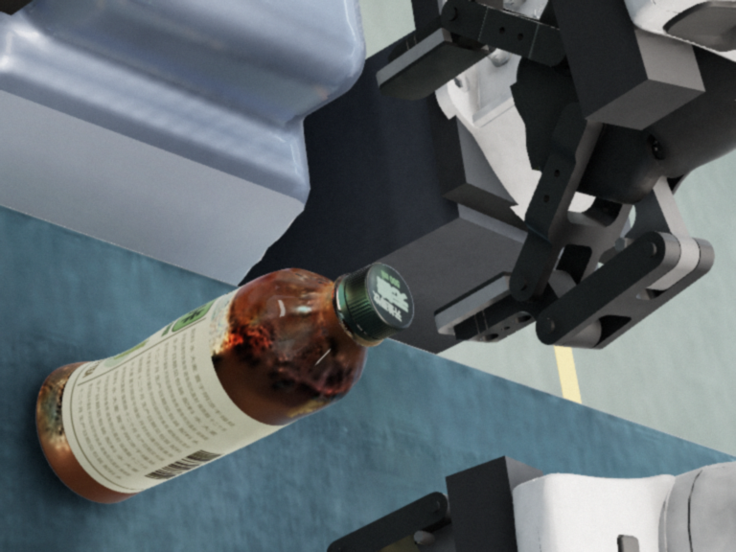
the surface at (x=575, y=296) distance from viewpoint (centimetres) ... 73.6
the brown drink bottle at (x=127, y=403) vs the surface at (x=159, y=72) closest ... brown drink bottle at (x=127, y=403)
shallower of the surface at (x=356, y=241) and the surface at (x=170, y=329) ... surface at (x=170, y=329)
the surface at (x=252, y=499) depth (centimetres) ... 114.5
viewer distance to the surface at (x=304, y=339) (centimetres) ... 95.9
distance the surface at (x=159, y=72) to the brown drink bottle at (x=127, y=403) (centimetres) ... 32.0
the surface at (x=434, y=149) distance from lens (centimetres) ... 139.7
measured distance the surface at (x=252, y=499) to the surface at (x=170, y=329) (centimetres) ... 16.5
